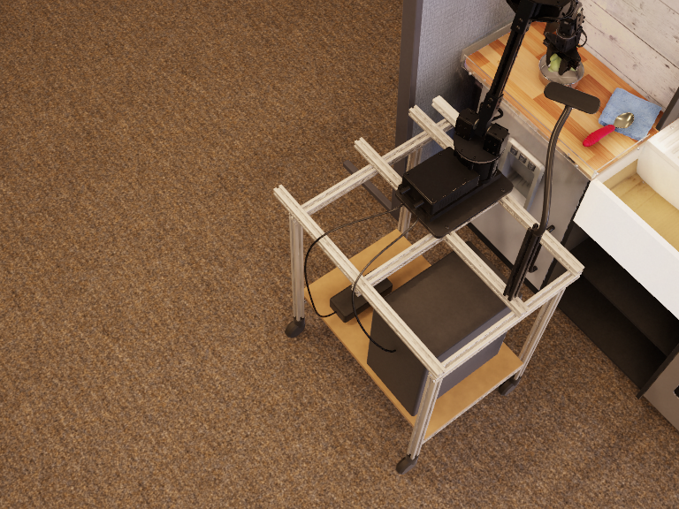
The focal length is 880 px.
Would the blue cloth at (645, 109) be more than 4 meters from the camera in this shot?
No.

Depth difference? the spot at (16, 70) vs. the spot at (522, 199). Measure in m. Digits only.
0.51

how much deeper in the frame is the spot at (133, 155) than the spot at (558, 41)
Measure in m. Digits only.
0.62

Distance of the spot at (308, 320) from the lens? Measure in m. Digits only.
2.15

